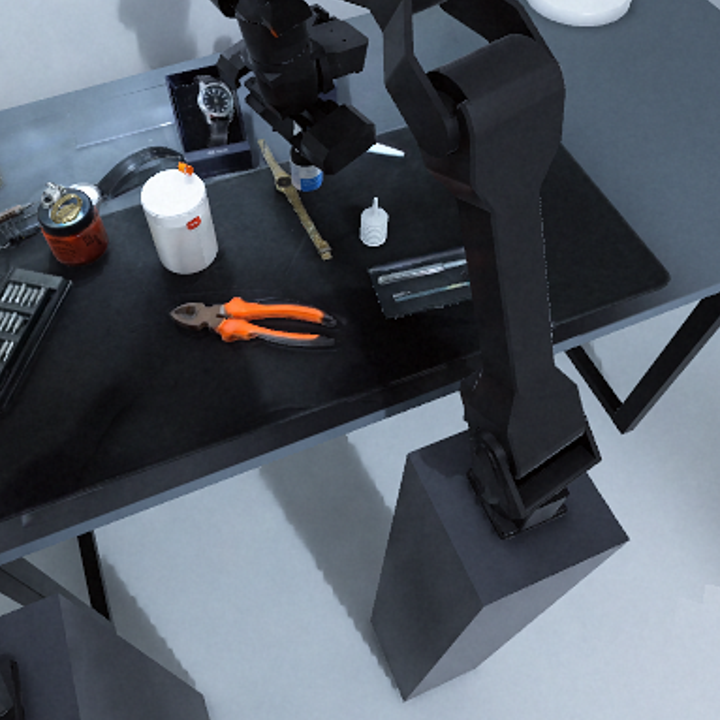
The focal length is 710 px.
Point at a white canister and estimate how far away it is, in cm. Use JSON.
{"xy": [187, 237], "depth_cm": 72.1}
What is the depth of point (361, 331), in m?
0.723
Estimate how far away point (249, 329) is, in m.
0.710
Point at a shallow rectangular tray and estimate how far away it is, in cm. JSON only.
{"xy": [440, 281], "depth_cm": 75.4}
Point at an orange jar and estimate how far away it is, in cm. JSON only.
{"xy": [76, 249], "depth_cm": 75.2}
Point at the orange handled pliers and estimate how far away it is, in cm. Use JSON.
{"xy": [222, 324], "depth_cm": 71.5}
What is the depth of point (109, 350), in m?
0.718
